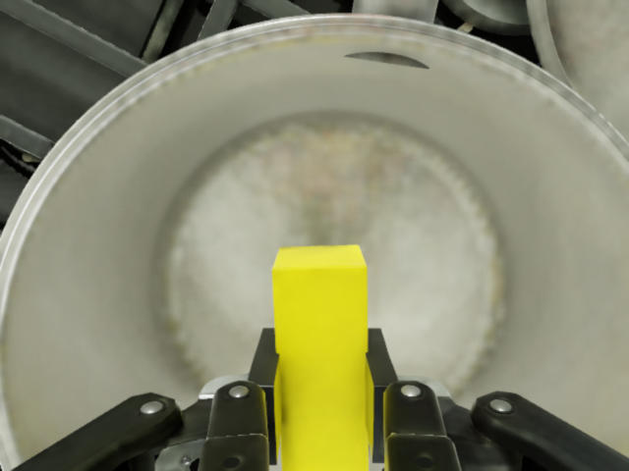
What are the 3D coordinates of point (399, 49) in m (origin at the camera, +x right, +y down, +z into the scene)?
(0.021, -0.045, 0.115)

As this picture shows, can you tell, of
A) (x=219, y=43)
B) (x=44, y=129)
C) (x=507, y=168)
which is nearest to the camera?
(x=219, y=43)

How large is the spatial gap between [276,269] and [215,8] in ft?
0.436

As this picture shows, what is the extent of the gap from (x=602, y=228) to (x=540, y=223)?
0.034 m

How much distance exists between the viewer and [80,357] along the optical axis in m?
0.162

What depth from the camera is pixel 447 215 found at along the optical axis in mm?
213

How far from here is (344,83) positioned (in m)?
0.153

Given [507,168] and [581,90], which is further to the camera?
[581,90]

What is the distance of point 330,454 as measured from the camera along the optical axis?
5.50 inches

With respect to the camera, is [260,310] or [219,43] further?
[260,310]

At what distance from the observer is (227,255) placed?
21.7 centimetres

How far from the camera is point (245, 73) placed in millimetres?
127

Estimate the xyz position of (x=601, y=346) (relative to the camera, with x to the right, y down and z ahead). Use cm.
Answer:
(9.4, 3.6, 15.5)

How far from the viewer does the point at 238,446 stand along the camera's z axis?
8.2cm

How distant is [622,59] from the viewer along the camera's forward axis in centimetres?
19.6

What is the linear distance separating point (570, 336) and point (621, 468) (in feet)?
0.315

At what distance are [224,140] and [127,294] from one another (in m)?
0.074
